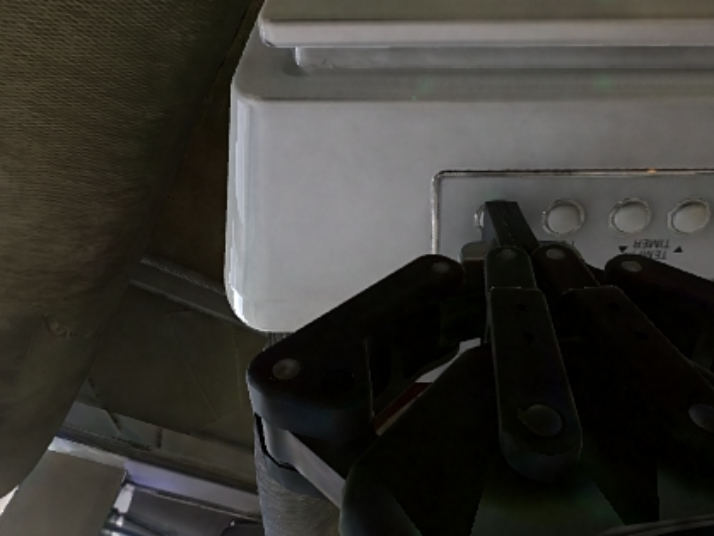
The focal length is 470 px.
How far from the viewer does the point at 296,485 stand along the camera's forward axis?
0.099m

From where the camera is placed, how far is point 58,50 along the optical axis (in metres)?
0.277

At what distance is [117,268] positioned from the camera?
0.482m

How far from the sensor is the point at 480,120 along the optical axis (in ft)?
0.515

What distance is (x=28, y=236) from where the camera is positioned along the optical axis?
384mm

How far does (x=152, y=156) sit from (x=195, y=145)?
817 millimetres

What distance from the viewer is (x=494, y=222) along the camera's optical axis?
0.145 m

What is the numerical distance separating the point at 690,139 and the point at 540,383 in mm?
132

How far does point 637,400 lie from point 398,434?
40mm

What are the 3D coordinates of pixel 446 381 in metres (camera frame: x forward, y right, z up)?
(0.089, 0.018, -0.020)

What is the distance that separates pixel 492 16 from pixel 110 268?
42.8cm

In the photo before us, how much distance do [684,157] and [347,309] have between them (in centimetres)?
13.8

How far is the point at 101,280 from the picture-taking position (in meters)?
0.477

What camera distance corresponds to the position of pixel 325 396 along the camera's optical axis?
8.5cm

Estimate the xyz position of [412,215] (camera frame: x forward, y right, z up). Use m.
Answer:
(0.179, 0.023, 0.021)

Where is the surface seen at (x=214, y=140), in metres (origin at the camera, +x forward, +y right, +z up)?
(1.117, -0.319, 0.307)

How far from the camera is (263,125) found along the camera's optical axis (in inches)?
6.57
